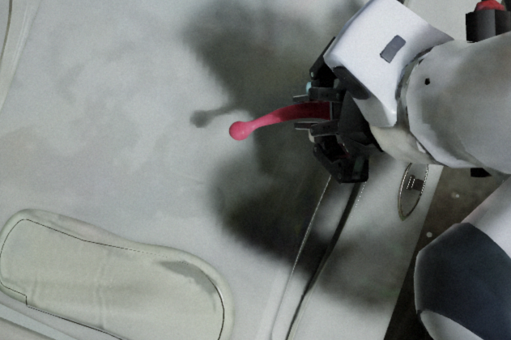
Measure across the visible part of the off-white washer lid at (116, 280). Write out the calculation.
Actual span: about 12.4 cm
Edge pixels: (97, 330), (132, 240)
Apparent span = sqrt((132 - 97)^2 + (330 - 240)^2) = 97 px
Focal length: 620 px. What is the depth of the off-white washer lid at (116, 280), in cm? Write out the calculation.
Distance = focal length * actual span / apparent span = 620 * 12.4 / 97 = 79.3 cm
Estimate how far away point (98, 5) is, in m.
0.81
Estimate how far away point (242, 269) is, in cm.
76.8
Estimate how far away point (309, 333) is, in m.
0.77
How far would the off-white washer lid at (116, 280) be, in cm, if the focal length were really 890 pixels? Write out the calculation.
Distance = focal length * actual span / apparent span = 890 * 12.4 / 97 = 113.8 cm
